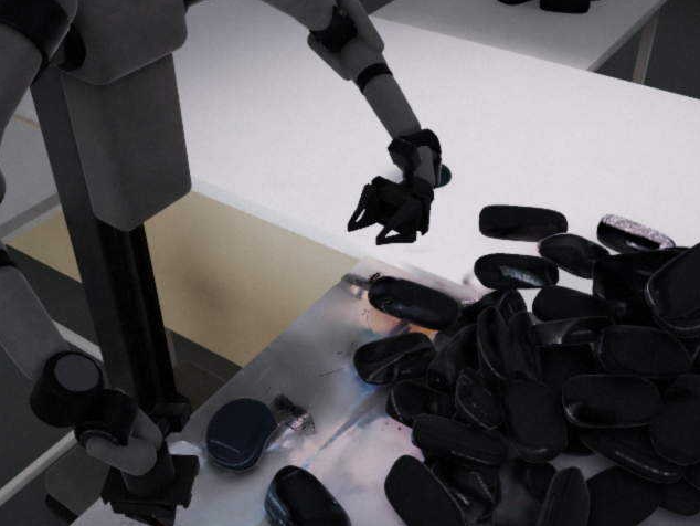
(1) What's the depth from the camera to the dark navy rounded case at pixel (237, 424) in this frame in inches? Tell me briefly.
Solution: Approximately 46.3 inches.
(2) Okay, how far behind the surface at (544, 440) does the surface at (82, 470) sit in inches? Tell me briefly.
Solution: About 30.7 inches further away.
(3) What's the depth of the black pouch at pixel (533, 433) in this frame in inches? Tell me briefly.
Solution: 43.5 inches or so.
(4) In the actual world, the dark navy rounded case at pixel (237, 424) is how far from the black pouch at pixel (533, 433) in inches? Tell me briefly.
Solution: About 16.1 inches.
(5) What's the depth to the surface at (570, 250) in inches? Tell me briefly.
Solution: Somewhere near 55.5 inches.
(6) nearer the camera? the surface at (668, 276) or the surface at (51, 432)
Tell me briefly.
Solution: Looks like the surface at (668, 276).
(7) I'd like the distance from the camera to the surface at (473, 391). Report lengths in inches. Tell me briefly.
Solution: Approximately 45.4 inches.
